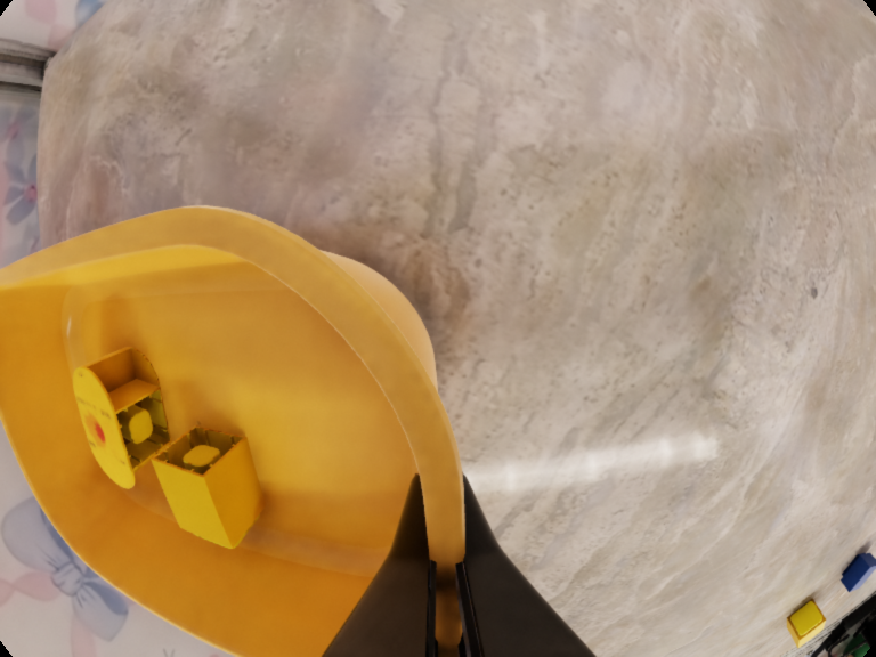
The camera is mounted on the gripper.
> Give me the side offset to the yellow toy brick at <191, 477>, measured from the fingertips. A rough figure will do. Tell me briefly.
Roughly 9 centimetres to the left.
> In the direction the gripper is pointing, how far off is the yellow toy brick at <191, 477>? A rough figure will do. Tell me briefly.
About 1 centimetre.
